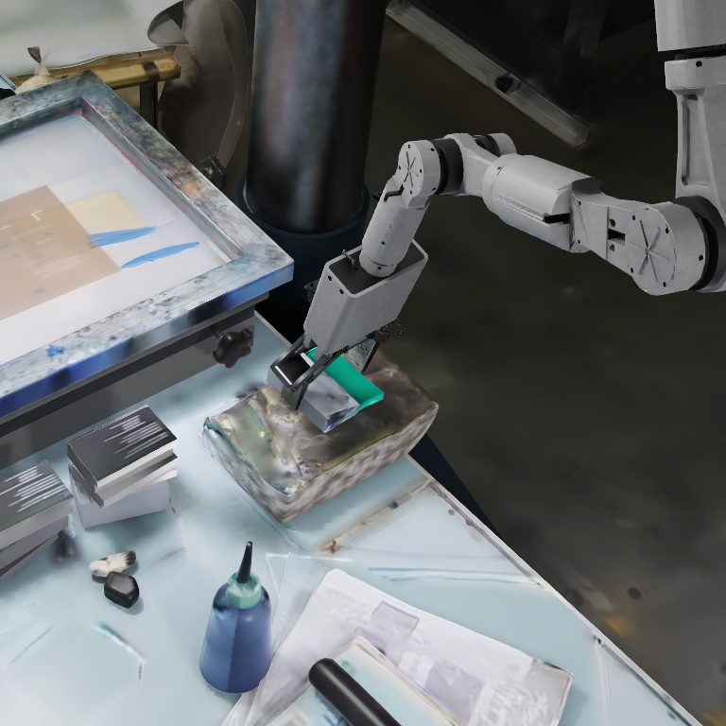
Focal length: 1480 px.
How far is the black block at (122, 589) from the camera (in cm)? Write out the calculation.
Physical size ≈ 3.4 cm
Edge pixels: (106, 581), (138, 597)
Size in pixels = √((138 - 106)² + (597 - 581)²) = 36 px
Distance from the camera = focal length × physical size / size in pixels = 1480 × 3.4 / 36 = 139.8 cm
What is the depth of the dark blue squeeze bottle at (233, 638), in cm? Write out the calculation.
Physical size ≈ 6.0 cm
Edge pixels: (204, 636), (272, 641)
Size in pixels = √((272 - 204)² + (641 - 636)²) = 68 px
Distance from the camera = focal length × physical size / size in pixels = 1480 × 6.0 / 68 = 130.6 cm
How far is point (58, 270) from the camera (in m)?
1.552
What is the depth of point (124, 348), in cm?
146.3
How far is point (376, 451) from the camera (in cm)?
150.1
